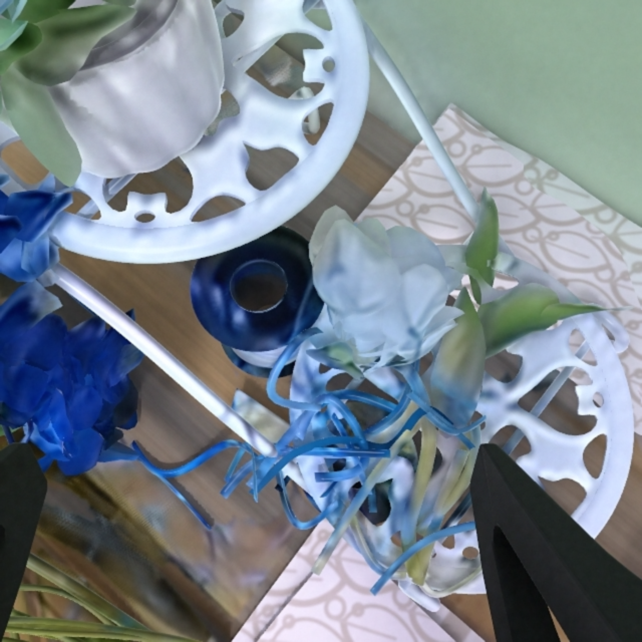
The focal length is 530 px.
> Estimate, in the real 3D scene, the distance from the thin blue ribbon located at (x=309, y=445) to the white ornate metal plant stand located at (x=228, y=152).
Taking depth into account, the thin blue ribbon located at (x=309, y=445) and the white ornate metal plant stand located at (x=228, y=152) are 174 mm apart.
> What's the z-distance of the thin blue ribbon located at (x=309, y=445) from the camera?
From the viewpoint of this photo, the thin blue ribbon located at (x=309, y=445) is 318 mm away.
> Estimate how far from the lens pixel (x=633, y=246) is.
Pixel (x=633, y=246) sits 377 mm from the camera.
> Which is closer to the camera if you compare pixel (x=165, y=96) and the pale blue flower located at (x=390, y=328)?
Checking pixel (x=165, y=96) against the pale blue flower located at (x=390, y=328), the one with less depth is pixel (x=165, y=96).
